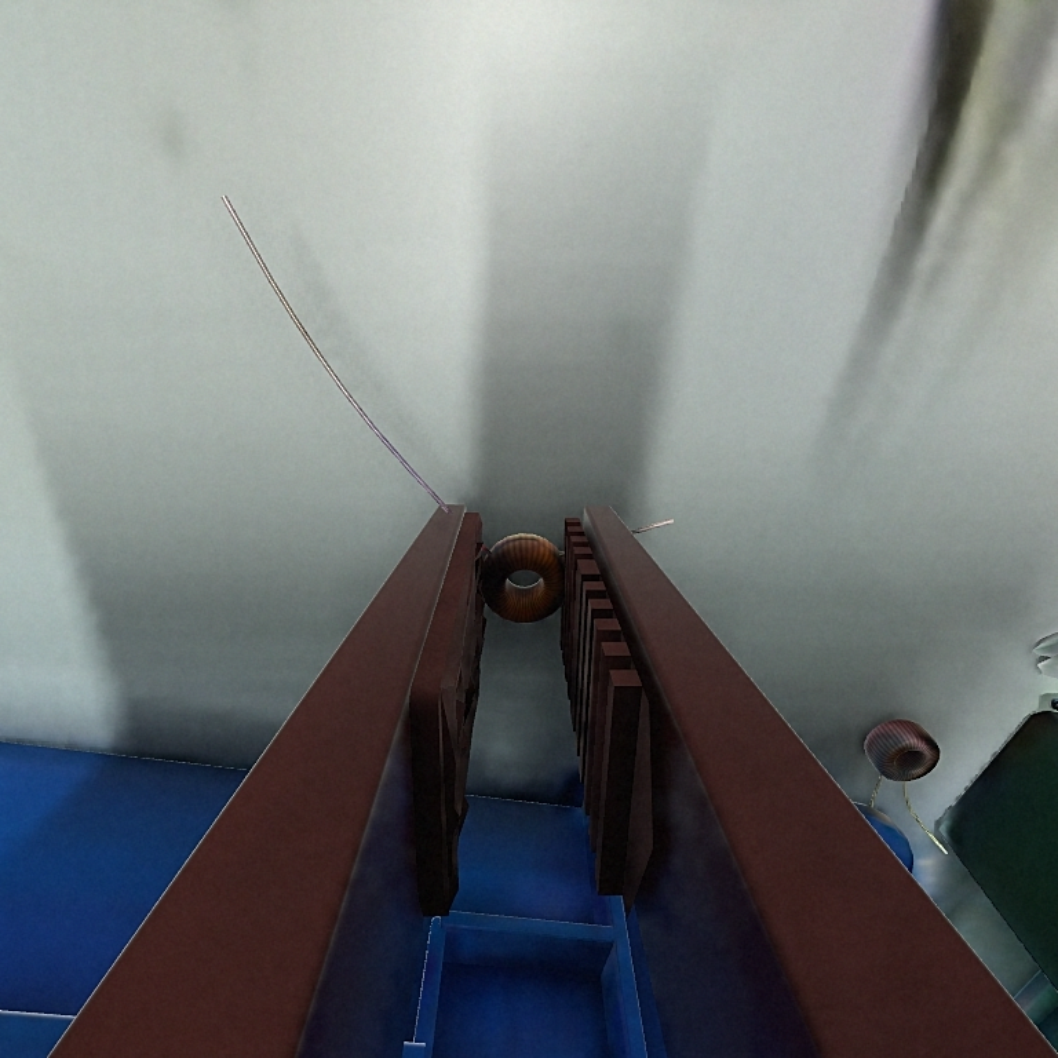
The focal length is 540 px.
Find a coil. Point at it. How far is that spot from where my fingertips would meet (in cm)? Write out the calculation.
Where the fingertips would meet: pixel (524, 578), depth ≈ 8.0 cm
Coil: pixel (533, 554), depth ≈ 7.2 cm
Ahead = object depth - fingertip depth = 7.2 - 8.0 = -0.8 cm
Right of the fingertips ≈ 0.1 cm
Down from the fingertips ≈ -0.4 cm
Distance = sqrt(ahead^2 + right^2 + down^2) = sqrt((-0.8)^2 + 0.1^2 + (-0.4)^2) = 0.9 cm
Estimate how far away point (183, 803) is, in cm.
10.5
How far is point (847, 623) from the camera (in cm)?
10.2
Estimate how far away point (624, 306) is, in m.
0.08
